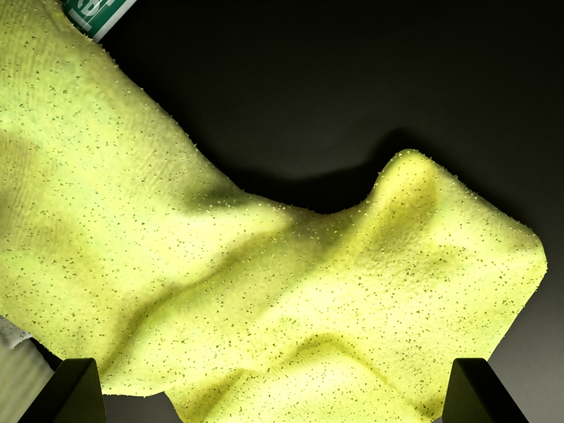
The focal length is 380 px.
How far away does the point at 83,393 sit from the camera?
8.5 cm

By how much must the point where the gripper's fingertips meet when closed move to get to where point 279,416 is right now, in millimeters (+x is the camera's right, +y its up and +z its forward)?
(0, -81, 117)

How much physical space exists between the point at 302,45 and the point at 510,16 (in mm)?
92

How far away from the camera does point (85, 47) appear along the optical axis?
145 millimetres

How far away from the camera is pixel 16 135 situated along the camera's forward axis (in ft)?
0.535

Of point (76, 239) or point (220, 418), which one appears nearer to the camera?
point (76, 239)

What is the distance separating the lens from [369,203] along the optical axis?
0.176 metres

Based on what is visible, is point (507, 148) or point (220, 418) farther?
point (220, 418)

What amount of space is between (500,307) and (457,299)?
30mm

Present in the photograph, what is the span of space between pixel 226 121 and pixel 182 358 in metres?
0.118

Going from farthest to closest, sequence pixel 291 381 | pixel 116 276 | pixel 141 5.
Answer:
pixel 291 381 > pixel 116 276 > pixel 141 5

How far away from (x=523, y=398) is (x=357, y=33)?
9.95 inches

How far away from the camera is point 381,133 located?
0.185 metres

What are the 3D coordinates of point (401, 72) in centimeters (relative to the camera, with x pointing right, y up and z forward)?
(5.5, 6.4, 17.5)

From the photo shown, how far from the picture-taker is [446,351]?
0.707 feet

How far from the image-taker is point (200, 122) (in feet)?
0.590

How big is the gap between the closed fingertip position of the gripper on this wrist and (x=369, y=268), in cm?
7.7

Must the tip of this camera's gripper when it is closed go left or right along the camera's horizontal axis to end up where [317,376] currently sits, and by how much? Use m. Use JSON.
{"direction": "right", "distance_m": 0.021}

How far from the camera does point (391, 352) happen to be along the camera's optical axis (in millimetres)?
209

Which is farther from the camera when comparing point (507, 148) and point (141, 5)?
point (507, 148)

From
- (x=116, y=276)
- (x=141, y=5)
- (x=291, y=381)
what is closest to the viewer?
(x=141, y=5)

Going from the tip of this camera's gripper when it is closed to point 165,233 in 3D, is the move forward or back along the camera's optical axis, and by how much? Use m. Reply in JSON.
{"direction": "forward", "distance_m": 0.062}

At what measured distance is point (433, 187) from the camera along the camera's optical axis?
0.175 meters

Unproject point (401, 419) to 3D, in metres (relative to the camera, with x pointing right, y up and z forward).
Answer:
(0.068, -0.119, 0.219)

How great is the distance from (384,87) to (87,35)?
12.6 centimetres

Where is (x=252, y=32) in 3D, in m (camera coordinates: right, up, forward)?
(-0.013, 0.078, 0.167)

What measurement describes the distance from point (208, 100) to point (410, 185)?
10.2cm
